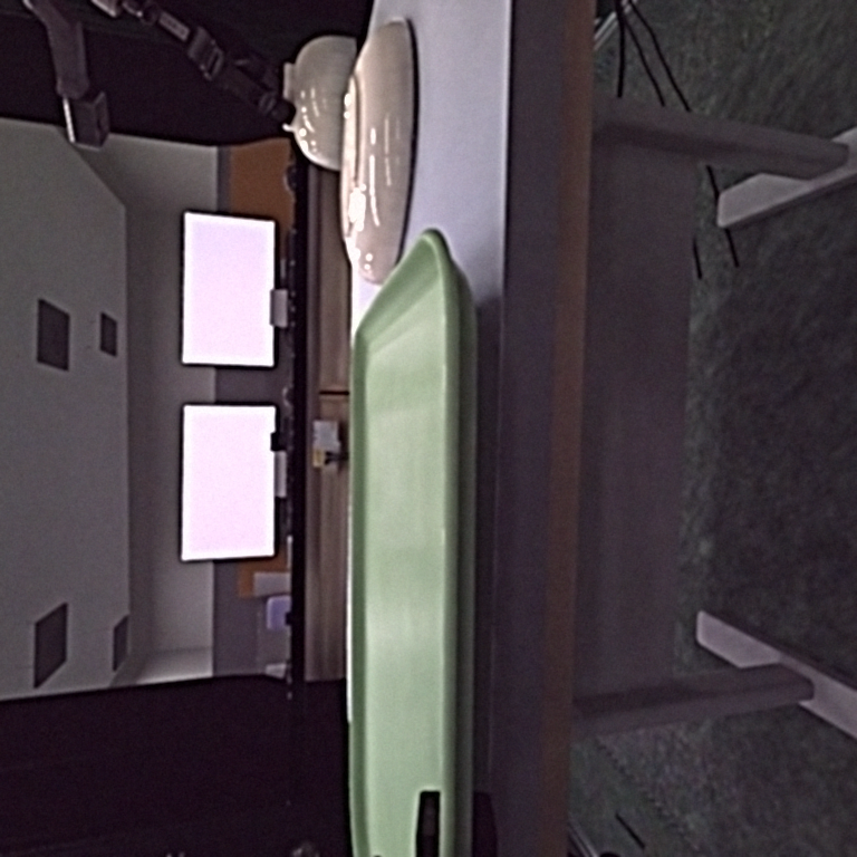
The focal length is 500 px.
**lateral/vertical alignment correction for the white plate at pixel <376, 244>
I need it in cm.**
5.0 cm left, 24.3 cm up

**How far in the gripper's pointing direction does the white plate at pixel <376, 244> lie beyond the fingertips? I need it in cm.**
approximately 19.1 cm

